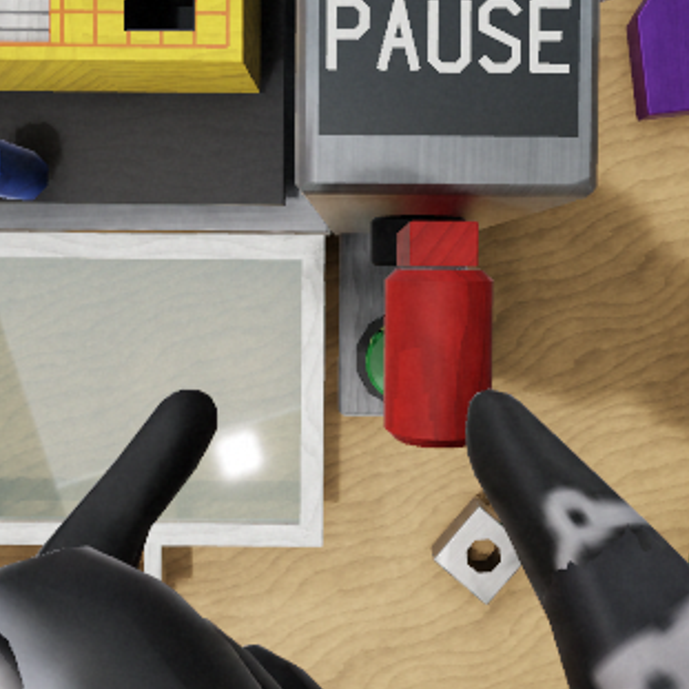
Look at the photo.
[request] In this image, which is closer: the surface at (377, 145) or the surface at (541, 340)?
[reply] The surface at (377, 145)
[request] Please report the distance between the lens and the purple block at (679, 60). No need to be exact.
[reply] 0.25 meters
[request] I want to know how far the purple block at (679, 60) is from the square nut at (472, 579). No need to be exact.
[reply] 0.21 meters
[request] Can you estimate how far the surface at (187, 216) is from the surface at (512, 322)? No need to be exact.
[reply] 0.13 meters
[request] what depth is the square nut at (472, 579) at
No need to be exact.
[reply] 0.28 meters
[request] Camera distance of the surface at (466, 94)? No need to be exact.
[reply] 0.11 meters
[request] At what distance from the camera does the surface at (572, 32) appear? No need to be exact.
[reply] 0.11 meters
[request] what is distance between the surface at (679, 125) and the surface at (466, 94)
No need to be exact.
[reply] 0.20 meters
